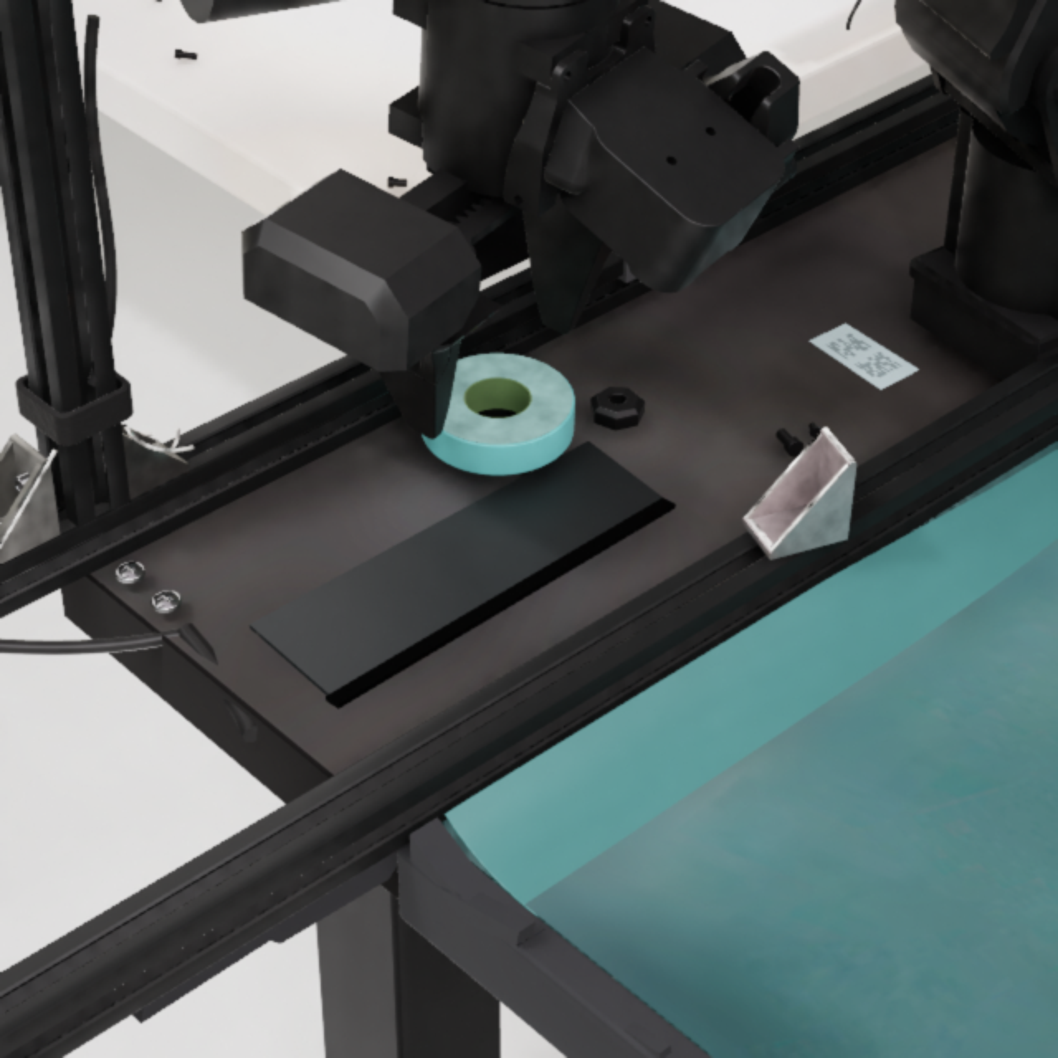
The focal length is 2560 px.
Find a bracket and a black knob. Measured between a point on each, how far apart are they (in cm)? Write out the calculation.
Bracket: at (815, 490), depth ≈ 78.8 cm
Black knob: at (624, 407), depth ≈ 86.0 cm
Offset in the image plane ≈ 6.3 cm
Depth offset = 86.0 − 78.8 = 7.2 cm
Straight-line distance = √(offset in the image plane² + depth offset²) = √(6.3² + 7.2²) = 9.6 cm
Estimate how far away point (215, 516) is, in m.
0.825
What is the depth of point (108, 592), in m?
0.794
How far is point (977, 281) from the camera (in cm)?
87.2
